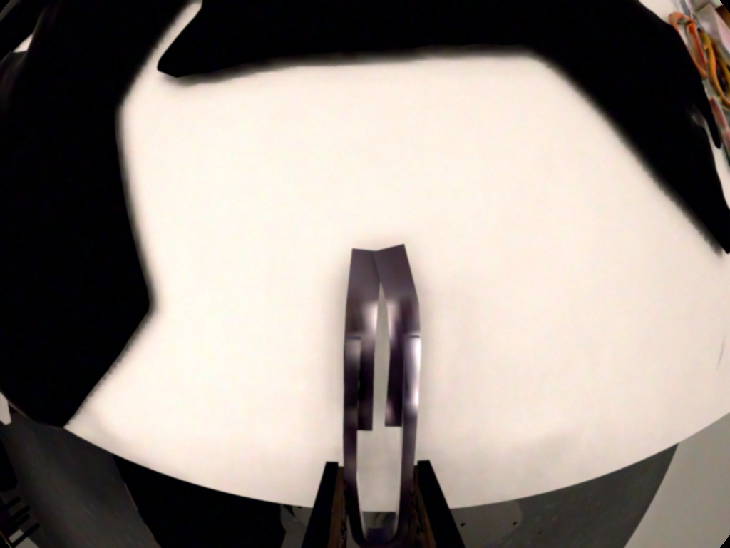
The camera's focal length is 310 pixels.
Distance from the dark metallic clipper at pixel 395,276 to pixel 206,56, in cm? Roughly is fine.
13
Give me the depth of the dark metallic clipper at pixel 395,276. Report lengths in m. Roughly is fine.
0.09
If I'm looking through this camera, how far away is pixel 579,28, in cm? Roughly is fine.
10
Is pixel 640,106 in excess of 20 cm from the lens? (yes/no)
no
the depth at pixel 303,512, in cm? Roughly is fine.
59
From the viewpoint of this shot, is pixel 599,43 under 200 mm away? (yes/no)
yes
